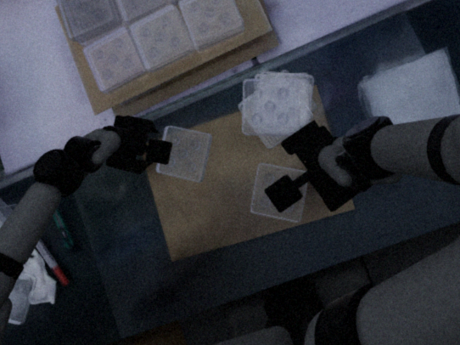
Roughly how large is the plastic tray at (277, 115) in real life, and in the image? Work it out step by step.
Actual size ≈ 10.3 cm
Edges: (271, 78), (271, 135)
Apparent size = 135 - 78 = 57 px
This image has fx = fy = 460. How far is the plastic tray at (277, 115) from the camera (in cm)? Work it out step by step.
Distance = focal length × actual size / apparent size = 460 × 10.3 / 57 = 83.1 cm
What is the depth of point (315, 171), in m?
0.692
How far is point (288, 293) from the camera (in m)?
1.369
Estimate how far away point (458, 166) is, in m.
0.374
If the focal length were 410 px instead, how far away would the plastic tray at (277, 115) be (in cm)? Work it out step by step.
Distance = focal length × actual size / apparent size = 410 × 10.3 / 57 = 74.1 cm
